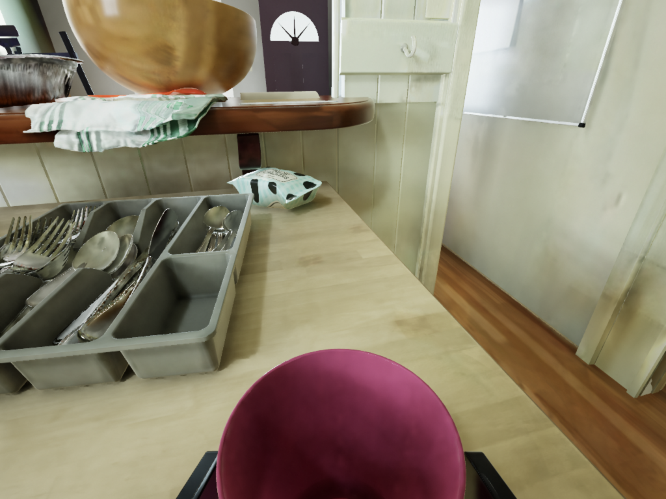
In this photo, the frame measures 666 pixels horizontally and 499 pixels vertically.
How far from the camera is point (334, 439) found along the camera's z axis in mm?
156

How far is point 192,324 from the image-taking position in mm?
283

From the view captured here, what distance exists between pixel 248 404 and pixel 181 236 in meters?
0.275

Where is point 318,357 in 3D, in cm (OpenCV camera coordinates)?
(-0.6, 4.6, 13.9)

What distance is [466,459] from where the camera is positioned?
4.51 inches

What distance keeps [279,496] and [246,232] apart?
0.314m

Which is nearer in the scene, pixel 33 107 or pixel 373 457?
pixel 373 457

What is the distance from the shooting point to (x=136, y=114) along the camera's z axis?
1.477 ft

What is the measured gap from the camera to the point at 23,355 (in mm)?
194

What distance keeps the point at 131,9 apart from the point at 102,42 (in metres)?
0.068

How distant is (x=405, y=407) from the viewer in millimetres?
133

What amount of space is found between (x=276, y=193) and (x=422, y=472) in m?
0.439

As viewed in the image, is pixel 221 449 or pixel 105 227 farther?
pixel 105 227

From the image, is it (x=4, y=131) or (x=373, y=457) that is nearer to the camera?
(x=373, y=457)

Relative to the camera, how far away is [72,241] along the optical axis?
0.395m

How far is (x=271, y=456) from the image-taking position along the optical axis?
137 mm

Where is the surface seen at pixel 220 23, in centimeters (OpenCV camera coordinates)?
(-16.2, -32.7, 47.1)
